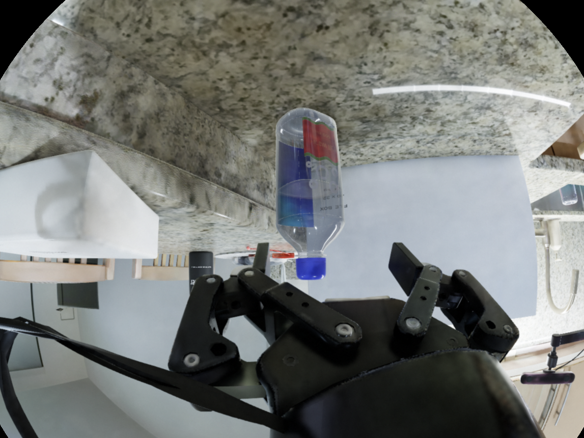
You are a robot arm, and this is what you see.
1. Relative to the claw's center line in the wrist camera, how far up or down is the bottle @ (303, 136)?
8.0 cm up
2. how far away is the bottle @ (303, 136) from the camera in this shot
~20.9 cm
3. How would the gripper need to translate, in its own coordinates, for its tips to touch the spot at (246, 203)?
7.9 cm to the left; 0.2 cm up; 12.1 cm forward
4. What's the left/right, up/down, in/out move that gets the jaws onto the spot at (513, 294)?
30.0 cm to the right; 8.8 cm down; 1.7 cm forward
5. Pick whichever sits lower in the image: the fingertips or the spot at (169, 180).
the fingertips
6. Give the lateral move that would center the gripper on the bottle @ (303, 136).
1.4 cm to the left
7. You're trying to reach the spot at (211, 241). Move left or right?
left
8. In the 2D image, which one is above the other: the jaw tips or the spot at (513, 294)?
the jaw tips
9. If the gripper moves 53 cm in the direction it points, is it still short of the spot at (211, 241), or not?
no
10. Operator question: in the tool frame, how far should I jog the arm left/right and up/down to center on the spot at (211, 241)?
17.1 cm to the left; 9.8 cm down
